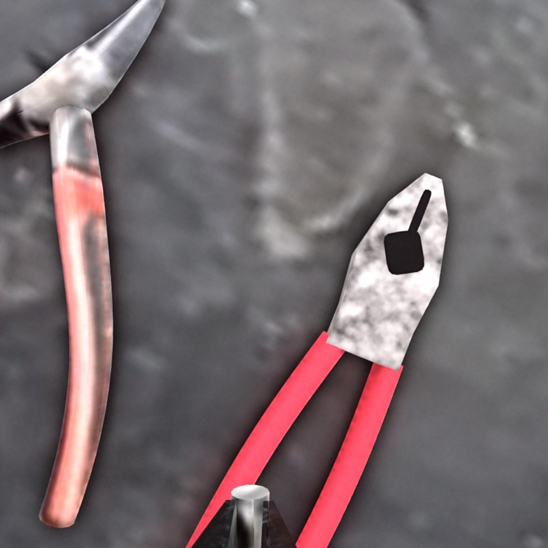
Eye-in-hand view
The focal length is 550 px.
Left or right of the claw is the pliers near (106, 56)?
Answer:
left
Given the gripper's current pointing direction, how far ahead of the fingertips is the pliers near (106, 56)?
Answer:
2.7 inches
